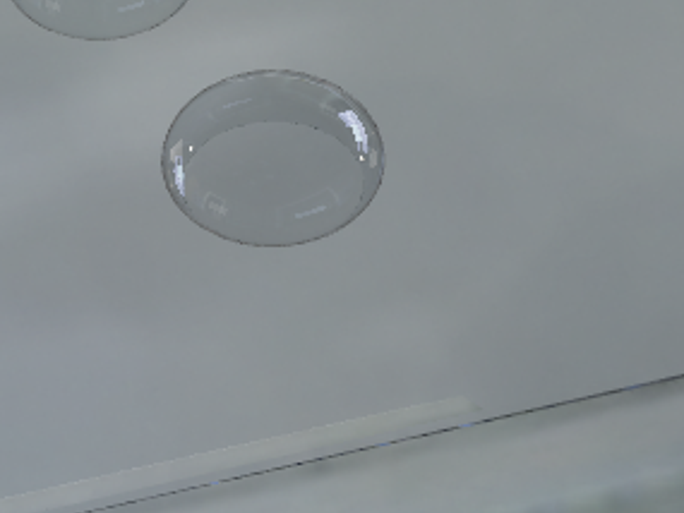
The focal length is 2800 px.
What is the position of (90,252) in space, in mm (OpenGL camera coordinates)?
(-21, 0, -229)

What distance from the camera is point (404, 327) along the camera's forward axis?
22.3 cm

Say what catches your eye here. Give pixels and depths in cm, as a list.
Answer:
- glass drop [229,161]: 22.7 cm

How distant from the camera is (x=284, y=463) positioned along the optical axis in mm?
213

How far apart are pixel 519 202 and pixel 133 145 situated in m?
0.033

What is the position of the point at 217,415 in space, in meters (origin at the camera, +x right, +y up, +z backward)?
(-0.010, -0.012, -0.216)

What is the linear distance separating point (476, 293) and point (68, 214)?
35 millimetres

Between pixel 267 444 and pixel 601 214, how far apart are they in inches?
1.47

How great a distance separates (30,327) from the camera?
0.732ft

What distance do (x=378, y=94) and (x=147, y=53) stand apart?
0.021m

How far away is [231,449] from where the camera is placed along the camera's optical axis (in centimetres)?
21.4

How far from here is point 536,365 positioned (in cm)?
22.0

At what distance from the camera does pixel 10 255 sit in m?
0.229

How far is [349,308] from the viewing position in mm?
225

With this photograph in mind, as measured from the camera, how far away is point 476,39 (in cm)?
24.9
